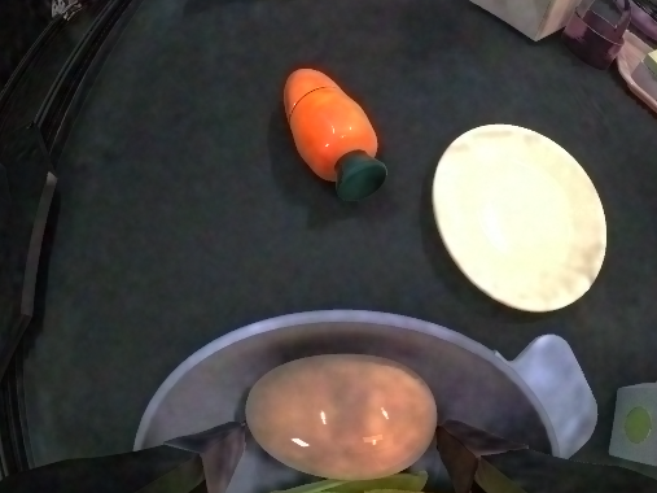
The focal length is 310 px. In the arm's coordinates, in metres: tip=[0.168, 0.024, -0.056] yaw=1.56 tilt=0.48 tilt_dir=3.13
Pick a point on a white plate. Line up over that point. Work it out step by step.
White plate: at (518, 257)
Where the gripper would land: (342, 422)
Error right in the image ≈ 0.079 m
Error up in the image ≈ 0.066 m
Image right, in the arm's axes = (cos(yaw), sin(yaw)) = (cos(1.56), sin(1.56)) = (0.011, 1.000)
Image up, in the arm's axes = (-sin(yaw), cos(yaw)) = (-1.000, 0.011)
Move = error right * image right + error up * image up = 0.079 * (0.011, 1.000) + 0.066 * (-1.000, 0.011) = (-0.065, 0.080) m
Goal = tip + move = (0.168, 0.024) + (-0.065, 0.080) = (0.103, 0.104) m
Distance to move = sqrt((-0.065)^2 + 0.080^2) = 0.103 m
Already lined up (within 0.02 m)? 0.103 >= 0.02, so no
